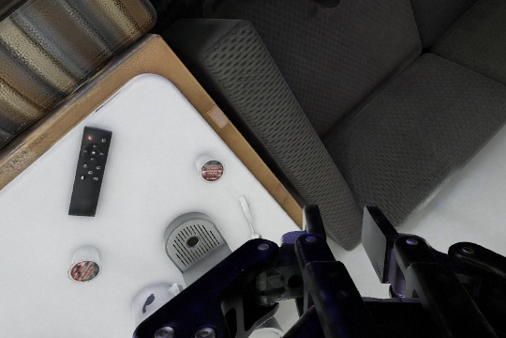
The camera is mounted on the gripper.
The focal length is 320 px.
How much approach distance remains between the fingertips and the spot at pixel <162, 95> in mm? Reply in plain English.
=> It's 382 millimetres.
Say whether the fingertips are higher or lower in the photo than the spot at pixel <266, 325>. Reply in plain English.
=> In the photo, the fingertips appear higher than the spot at pixel <266, 325>.
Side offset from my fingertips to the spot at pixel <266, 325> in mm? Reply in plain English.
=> That's 49 millimetres left.
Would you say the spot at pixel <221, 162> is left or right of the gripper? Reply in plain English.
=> Left, as far as I can tell.
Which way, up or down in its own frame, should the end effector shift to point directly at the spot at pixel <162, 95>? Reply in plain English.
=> You'd move up.
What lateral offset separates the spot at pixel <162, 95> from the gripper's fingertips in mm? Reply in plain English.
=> From here, 231 millimetres left.
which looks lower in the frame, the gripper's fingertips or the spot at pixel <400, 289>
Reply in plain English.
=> The spot at pixel <400, 289> is lower in the frame.
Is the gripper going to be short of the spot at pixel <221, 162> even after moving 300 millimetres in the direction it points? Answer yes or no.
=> yes
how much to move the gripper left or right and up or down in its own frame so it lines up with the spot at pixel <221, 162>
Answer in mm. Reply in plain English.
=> Move 141 millimetres left and 75 millimetres down.
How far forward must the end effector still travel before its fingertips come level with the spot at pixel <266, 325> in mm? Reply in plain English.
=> 177 millimetres forward.
